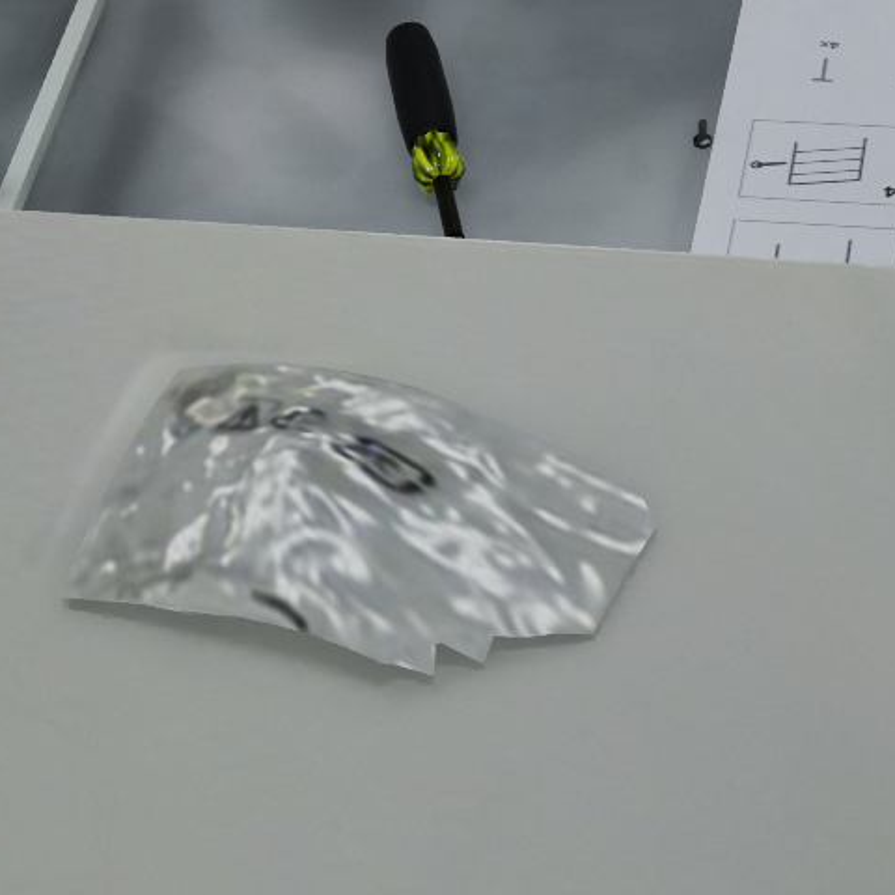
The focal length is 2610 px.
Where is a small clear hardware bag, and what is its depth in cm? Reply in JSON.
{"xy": [418, 537], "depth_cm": 68.9}
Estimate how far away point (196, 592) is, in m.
0.69
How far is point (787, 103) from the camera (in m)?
1.30
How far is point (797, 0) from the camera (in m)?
1.36
